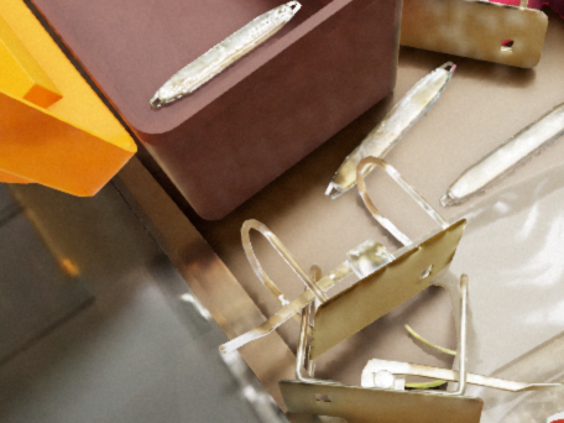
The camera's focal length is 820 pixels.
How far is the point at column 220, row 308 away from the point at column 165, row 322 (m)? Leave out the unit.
0.034
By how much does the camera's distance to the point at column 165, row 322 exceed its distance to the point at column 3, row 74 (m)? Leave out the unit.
0.059
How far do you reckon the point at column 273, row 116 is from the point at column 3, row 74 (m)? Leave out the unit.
0.135
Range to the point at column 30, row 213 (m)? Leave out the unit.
0.477
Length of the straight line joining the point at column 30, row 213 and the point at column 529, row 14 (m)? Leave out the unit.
0.307
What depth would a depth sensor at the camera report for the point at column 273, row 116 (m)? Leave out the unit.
0.433
